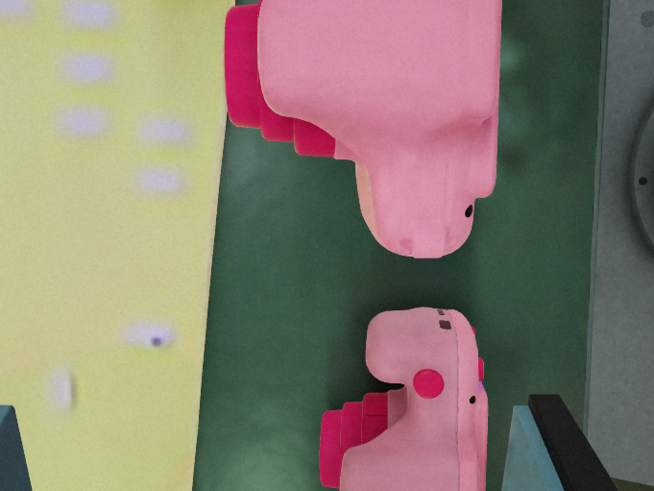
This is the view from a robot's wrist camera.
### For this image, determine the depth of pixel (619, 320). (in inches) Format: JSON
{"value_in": 23.5}

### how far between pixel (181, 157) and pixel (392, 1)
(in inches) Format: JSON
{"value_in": 5.4}

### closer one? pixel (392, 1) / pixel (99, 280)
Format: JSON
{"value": "pixel (392, 1)"}

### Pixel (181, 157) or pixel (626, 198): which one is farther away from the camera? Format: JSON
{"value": "pixel (626, 198)"}

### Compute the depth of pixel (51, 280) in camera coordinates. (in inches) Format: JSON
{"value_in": 9.4}

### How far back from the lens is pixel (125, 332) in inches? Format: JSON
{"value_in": 9.6}

